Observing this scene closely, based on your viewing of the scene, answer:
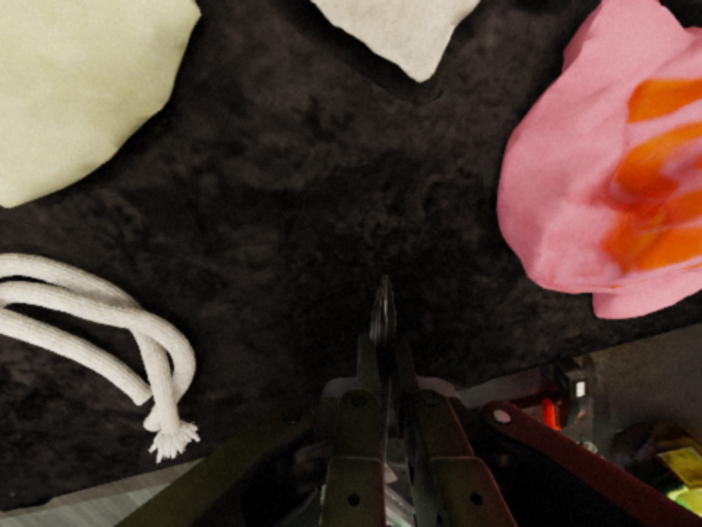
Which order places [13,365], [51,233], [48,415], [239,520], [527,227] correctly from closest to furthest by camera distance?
1. [239,520]
2. [527,227]
3. [51,233]
4. [13,365]
5. [48,415]

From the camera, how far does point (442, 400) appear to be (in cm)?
8.3

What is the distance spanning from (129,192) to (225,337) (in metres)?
0.110

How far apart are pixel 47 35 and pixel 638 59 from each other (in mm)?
240

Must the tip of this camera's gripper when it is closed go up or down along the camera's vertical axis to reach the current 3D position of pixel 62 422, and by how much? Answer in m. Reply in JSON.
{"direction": "down", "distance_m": 0.089}

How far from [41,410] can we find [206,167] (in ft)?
0.816

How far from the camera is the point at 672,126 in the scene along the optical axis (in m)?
0.116

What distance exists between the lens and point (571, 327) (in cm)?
21.2

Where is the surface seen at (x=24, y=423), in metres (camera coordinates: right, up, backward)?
(-0.267, -0.131, -0.238)

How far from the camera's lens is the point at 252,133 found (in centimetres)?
15.7

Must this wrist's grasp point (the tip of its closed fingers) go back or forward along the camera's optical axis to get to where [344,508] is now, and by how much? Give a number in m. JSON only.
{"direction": "back", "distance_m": 0.078}

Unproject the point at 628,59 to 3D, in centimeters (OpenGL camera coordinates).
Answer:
(12.1, 8.9, -12.2)

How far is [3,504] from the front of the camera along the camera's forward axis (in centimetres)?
27.8

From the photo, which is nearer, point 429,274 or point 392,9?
point 392,9

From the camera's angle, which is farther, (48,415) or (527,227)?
(48,415)

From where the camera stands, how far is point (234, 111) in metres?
0.153

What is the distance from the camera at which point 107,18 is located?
11.5 centimetres

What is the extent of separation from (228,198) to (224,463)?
5.58 inches

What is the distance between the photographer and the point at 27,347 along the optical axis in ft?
0.685

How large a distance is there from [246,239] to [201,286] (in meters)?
0.047

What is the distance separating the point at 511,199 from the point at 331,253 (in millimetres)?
109

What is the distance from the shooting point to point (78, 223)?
17.4 centimetres

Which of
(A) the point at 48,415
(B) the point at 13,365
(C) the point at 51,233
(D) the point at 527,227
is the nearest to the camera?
(D) the point at 527,227

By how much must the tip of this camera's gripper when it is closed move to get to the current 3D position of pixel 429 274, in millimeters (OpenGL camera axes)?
(39, 34, -62)

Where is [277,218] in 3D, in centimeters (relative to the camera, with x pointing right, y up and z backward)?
(-4.5, 2.8, -17.6)

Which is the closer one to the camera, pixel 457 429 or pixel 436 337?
pixel 457 429

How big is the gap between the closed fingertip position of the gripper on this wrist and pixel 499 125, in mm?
140
